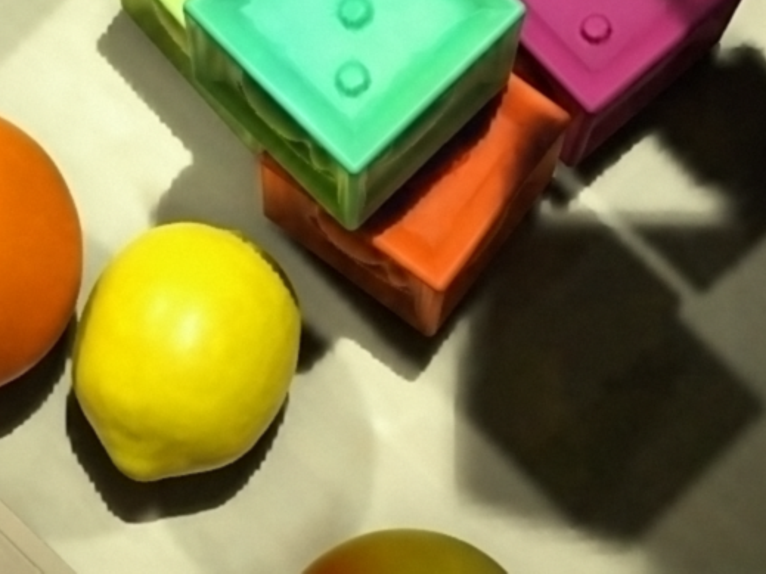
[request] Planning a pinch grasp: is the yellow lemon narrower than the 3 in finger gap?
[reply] yes
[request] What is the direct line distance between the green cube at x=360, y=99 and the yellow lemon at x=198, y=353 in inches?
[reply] 3.1 in
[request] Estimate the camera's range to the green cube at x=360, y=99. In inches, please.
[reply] 21.5 in
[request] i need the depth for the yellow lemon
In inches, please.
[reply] 23.1 in
